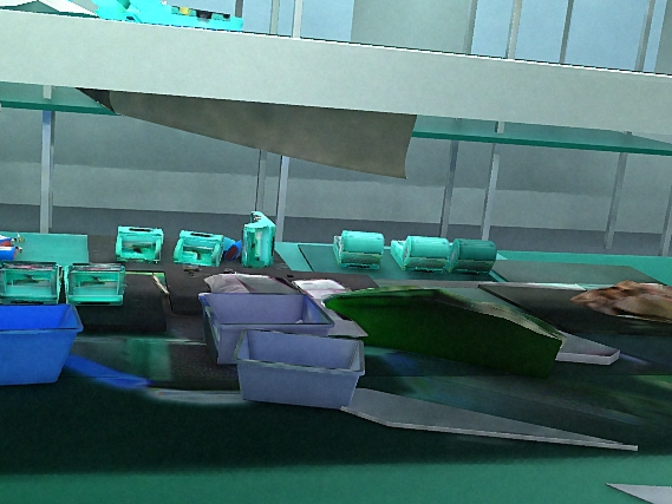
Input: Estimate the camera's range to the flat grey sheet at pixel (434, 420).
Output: about 100.0cm
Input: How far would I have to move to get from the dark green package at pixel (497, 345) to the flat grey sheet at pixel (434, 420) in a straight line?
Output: about 22.8cm
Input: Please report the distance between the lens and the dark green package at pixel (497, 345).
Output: about 119.1cm
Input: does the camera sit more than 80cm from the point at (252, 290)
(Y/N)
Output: Y
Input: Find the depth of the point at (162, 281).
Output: about 145.1cm
